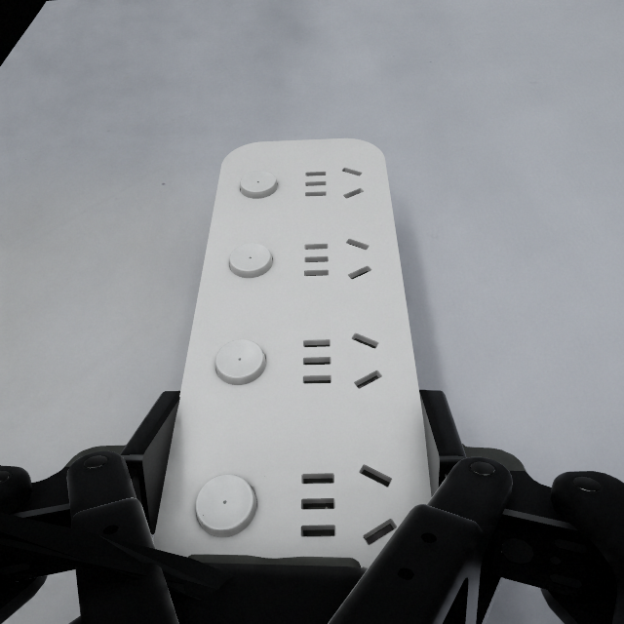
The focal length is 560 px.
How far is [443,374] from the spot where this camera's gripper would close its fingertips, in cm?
6.3

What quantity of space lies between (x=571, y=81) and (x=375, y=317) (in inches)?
10.20

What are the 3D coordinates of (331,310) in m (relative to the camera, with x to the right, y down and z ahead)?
(0.006, 0.000, 0.172)

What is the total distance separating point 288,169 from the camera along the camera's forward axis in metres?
0.222

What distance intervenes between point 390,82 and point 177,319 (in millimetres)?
216

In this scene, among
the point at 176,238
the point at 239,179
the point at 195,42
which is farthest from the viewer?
the point at 195,42

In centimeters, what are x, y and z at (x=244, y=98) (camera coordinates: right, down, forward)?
(-4.2, -13.3, 34.6)

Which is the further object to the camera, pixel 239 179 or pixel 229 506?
pixel 239 179

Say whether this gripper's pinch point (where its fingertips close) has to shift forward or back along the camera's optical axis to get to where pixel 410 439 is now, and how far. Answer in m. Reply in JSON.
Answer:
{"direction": "back", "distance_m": 0.026}

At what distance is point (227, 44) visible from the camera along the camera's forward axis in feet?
1.304

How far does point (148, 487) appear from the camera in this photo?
13.0 centimetres

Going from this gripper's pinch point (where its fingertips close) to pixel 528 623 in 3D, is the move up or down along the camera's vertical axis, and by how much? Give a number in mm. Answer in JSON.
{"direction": "down", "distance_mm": 55}

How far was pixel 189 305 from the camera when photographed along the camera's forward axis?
236 millimetres

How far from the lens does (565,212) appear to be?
0.855ft

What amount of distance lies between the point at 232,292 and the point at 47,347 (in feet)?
0.315

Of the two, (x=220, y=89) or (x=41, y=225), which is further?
(x=220, y=89)

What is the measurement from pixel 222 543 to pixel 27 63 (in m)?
0.394

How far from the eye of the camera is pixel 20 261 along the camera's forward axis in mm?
260

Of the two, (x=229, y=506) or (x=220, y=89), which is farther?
(x=220, y=89)

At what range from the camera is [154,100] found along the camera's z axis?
351mm

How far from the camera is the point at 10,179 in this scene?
304 mm

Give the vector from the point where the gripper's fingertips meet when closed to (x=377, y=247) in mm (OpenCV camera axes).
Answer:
(25, -52, 21)

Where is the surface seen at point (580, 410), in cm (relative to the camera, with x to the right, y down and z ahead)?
(9.3, 3.4, 19.3)

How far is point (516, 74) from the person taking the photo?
347 mm

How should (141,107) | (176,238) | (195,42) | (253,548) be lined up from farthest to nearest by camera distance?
1. (195,42)
2. (141,107)
3. (176,238)
4. (253,548)

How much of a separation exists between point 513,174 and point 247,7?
0.911 feet

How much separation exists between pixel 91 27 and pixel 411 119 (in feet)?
0.896
